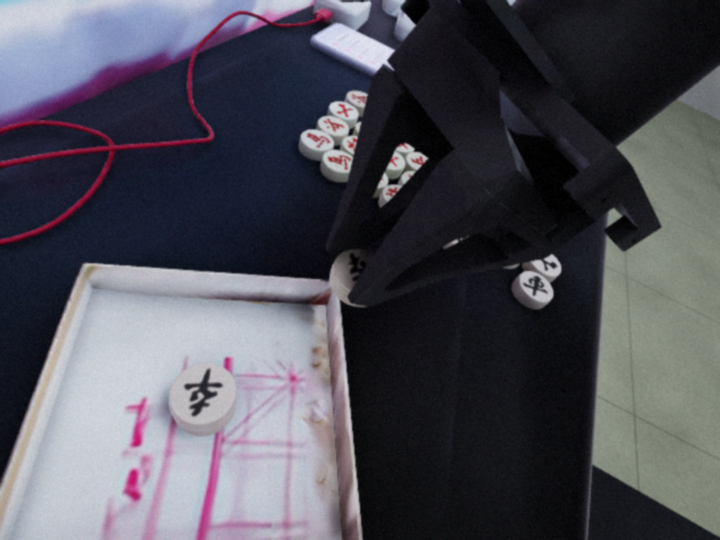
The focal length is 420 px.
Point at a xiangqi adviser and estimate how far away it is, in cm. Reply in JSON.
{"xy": [348, 116], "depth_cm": 35.4}
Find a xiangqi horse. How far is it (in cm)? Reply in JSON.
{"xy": [312, 140], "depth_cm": 32.0}
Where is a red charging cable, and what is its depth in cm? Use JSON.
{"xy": [200, 44], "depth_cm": 34.9}
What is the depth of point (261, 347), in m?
0.213
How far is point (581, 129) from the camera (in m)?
0.099
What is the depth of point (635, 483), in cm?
106.5
